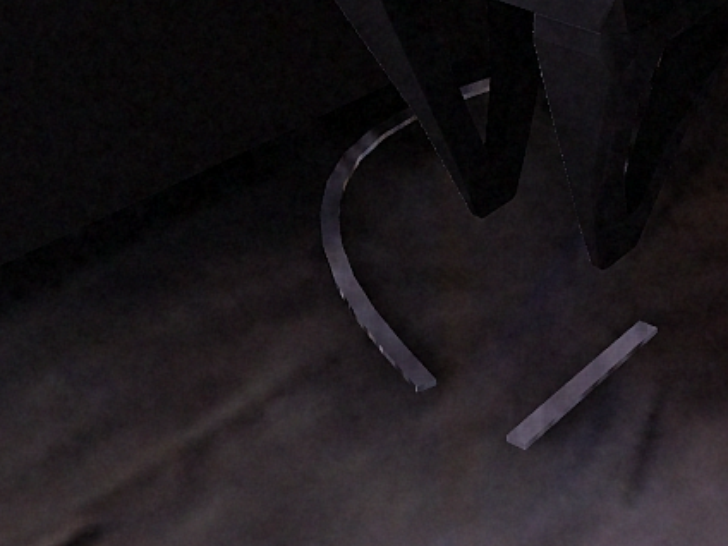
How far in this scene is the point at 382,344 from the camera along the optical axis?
14.42 inches

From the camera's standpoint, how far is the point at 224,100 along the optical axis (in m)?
0.376

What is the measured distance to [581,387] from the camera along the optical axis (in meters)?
0.344

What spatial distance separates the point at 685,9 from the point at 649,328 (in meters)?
0.143

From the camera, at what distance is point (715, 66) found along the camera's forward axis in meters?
0.273

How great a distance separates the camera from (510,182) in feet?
1.055

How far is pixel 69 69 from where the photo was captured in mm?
338

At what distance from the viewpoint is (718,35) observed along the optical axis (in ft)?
0.889

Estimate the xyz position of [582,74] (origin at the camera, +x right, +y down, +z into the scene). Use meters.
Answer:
(0.041, -0.037, 0.239)

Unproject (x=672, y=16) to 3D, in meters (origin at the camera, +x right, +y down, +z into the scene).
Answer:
(0.057, -0.048, 0.235)

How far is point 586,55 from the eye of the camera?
0.233 metres

